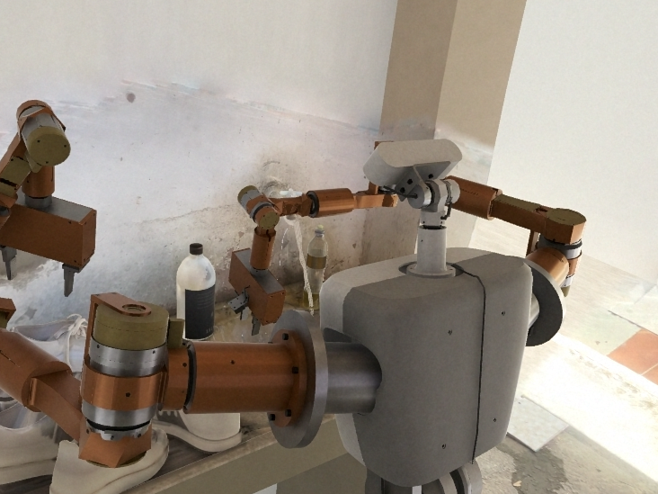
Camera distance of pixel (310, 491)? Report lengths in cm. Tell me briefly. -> I'd say 181 cm.
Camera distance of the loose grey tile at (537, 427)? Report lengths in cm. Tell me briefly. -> I'd say 260 cm.
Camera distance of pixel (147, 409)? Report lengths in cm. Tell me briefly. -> I'd say 60 cm.
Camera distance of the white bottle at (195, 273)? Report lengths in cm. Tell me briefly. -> I'd say 135 cm.
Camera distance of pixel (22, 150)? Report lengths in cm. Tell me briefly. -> I'd say 73 cm.
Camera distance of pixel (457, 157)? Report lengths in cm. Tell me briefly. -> I'd say 81 cm.
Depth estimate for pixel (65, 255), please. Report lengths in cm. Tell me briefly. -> Roughly 85 cm from the viewpoint.
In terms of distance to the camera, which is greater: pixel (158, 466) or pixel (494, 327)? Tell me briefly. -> Looks like pixel (158, 466).
